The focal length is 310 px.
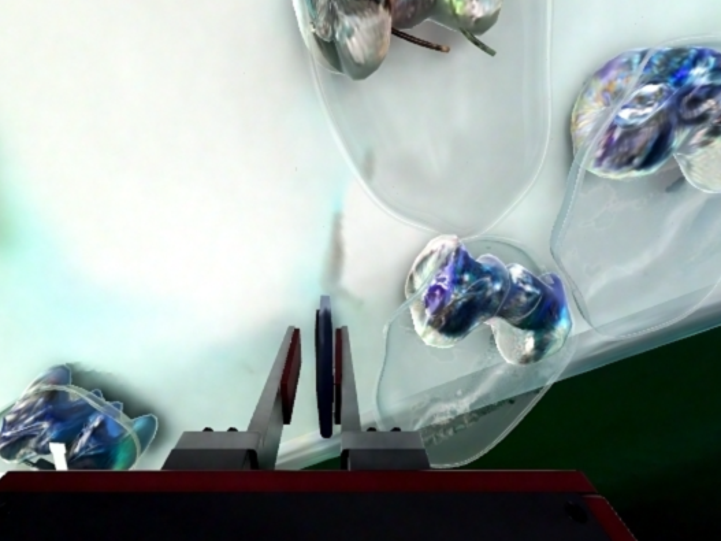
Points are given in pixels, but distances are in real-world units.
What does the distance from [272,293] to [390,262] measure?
0.082 m

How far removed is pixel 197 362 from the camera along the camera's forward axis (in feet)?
0.732

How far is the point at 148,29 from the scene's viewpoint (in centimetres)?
14.3

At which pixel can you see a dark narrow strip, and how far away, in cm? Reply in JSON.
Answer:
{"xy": [324, 389], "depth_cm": 23.4}

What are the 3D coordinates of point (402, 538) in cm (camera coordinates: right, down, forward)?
(0.9, 6.0, 7.5)

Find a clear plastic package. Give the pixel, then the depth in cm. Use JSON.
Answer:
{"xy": [494, 352], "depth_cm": 22.8}

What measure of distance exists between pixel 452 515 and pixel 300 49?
0.199m

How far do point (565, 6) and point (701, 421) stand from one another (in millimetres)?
333

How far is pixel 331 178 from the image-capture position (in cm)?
17.9

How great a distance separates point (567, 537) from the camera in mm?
78

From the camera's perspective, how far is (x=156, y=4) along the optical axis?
0.139m

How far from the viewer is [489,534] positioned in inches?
3.04

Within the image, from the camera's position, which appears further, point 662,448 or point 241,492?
point 662,448

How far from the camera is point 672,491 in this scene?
31.2cm

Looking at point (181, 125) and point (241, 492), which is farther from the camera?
point (181, 125)

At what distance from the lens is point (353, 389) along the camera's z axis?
127 mm

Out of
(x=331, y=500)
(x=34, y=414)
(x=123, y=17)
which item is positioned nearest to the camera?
(x=331, y=500)

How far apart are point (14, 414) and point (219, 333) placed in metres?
0.135

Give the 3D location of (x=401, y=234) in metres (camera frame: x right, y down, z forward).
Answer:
(0.024, -0.025, 0.196)
